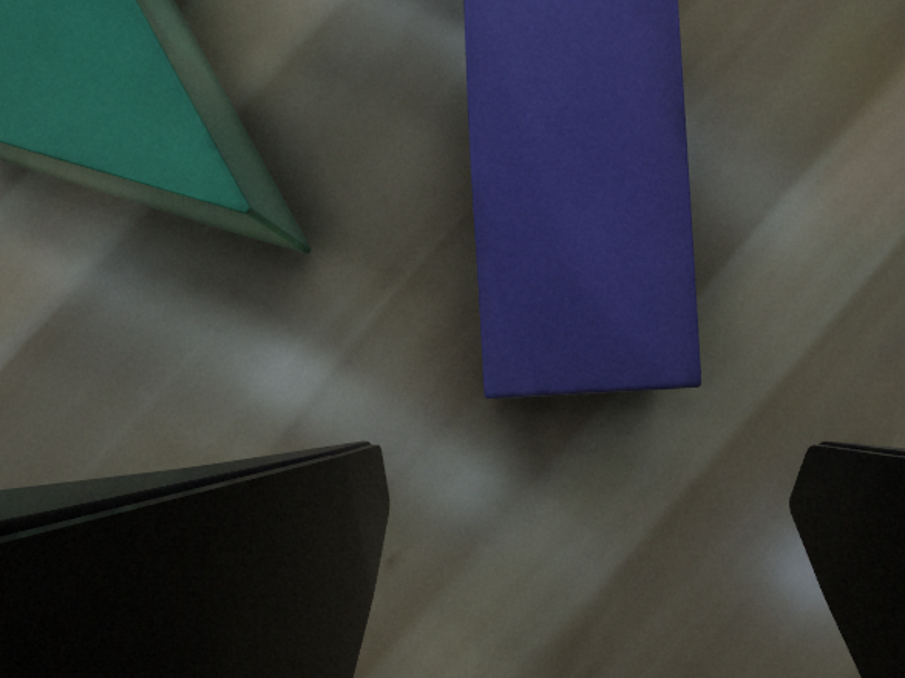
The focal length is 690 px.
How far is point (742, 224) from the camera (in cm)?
15.6
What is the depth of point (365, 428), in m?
0.15
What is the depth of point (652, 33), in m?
0.12
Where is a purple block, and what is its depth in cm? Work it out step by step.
Pixel: (533, 76)
Opposite edges: (471, 183), (688, 170)
Apparent span = √((688 − 471)² + (183 − 170)²) = 217 px
Actual span ≈ 3.7 cm
Depth = focal length × actual span / apparent span = 690 × 3.7 / 217 = 11.8 cm
